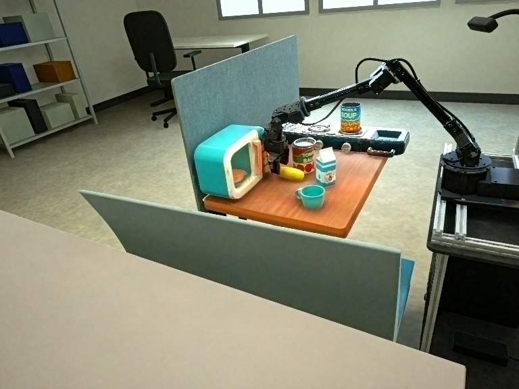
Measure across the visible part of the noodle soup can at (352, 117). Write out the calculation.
Actual span ≈ 6.1 cm
Endpoints: (340, 117), (360, 117)
Apparent span = 360 - 340 = 20 px
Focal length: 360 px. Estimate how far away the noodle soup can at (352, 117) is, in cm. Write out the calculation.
Distance = focal length * actual span / apparent span = 360 * 6.1 / 20 = 109.8 cm
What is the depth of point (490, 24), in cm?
81.8
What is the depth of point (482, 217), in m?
0.845
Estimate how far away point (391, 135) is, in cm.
117.7
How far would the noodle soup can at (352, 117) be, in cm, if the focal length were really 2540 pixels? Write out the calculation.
Distance = focal length * actual span / apparent span = 2540 * 6.1 / 20 = 774.7 cm
